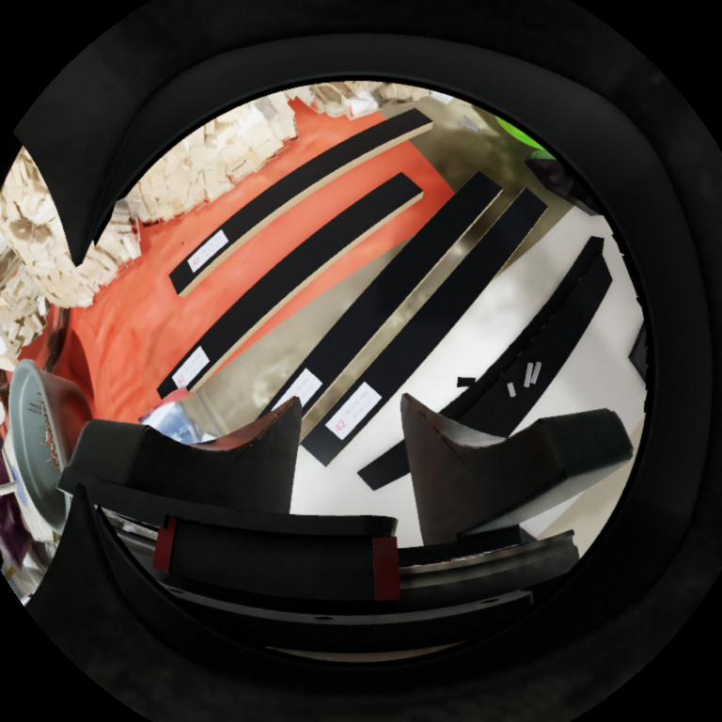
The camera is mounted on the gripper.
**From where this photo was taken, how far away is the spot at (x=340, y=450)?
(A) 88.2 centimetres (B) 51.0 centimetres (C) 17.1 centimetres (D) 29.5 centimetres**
D

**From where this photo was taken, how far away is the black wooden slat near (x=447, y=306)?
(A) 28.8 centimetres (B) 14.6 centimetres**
A

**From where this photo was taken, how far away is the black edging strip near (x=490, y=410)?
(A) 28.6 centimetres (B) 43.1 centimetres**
A

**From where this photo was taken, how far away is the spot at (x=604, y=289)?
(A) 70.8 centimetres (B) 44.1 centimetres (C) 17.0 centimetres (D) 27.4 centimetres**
D

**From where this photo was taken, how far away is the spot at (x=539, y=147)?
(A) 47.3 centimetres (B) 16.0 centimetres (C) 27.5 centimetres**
C

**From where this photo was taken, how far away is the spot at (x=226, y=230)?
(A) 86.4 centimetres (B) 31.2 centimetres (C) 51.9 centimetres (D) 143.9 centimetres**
B

